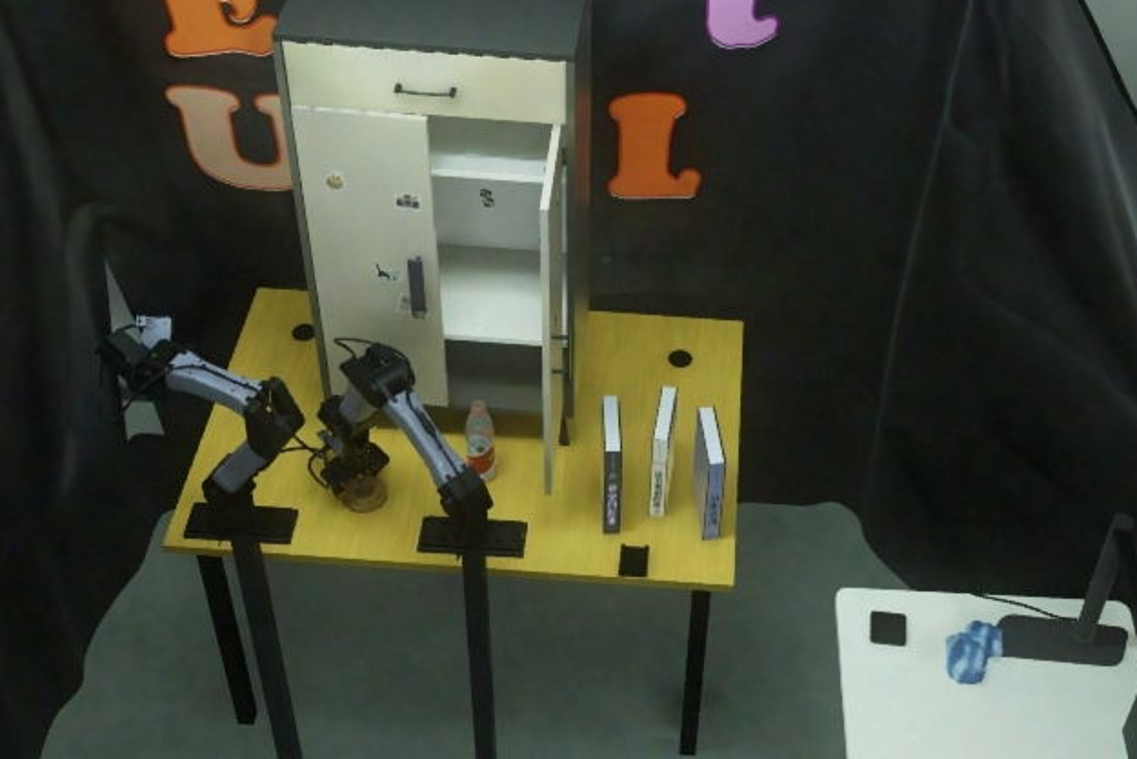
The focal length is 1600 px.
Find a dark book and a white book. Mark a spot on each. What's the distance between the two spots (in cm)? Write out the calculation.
Dark book: at (615, 463), depth ≈ 333.1 cm
White book: at (661, 450), depth ≈ 338.4 cm
Offset across the image ≈ 9.5 cm
Depth offset = 338.4 - 333.1 = 5.3 cm
Straight-line distance = sqrt(offset across the image^2 + depth offset^2) = sqrt(9.5^2 + 5.3^2) = 10.9 cm
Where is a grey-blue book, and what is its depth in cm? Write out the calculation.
Position in the image: (712, 495)
Opposite edges: (703, 540), (714, 406)
Apparent span = sqrt((714 - 703)^2 + (540 - 406)^2) = 134 px
Actual span ≈ 29.5 cm
Distance from the camera = focal length * actual span / apparent span = 1600 * 29.5 / 134 = 352.2 cm
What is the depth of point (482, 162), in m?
3.17
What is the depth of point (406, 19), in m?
3.00
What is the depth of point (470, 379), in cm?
362.4
